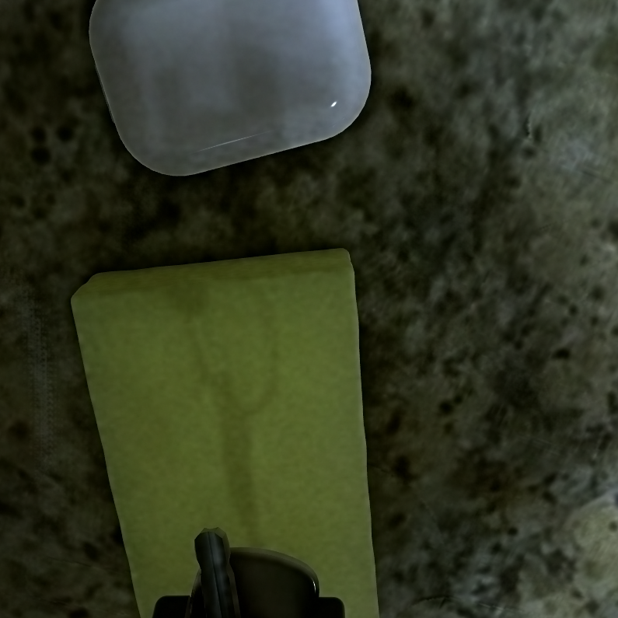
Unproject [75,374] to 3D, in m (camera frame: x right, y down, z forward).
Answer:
(-0.065, 0.018, 0.198)

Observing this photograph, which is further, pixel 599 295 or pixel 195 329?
pixel 599 295

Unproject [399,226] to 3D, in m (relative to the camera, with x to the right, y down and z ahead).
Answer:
(0.024, -0.021, 0.189)

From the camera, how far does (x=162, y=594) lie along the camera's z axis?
0.198 meters

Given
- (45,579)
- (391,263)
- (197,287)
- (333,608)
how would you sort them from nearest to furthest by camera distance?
1. (333,608)
2. (197,287)
3. (391,263)
4. (45,579)

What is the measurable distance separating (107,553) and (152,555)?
0.092 feet

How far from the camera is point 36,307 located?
7.57 inches

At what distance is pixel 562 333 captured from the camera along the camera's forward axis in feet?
0.651

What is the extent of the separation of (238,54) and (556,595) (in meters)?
0.183

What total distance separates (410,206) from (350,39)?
0.047m

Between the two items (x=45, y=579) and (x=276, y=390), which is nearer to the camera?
(x=276, y=390)

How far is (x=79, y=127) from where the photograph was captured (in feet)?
0.590

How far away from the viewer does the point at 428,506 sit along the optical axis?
0.697 feet

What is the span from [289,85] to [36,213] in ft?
0.246

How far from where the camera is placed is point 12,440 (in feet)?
0.666

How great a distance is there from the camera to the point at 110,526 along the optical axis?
0.694ft

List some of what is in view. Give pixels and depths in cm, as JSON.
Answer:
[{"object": "small white container", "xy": [217, 58], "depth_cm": 15.6}]

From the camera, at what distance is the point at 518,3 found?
0.574ft
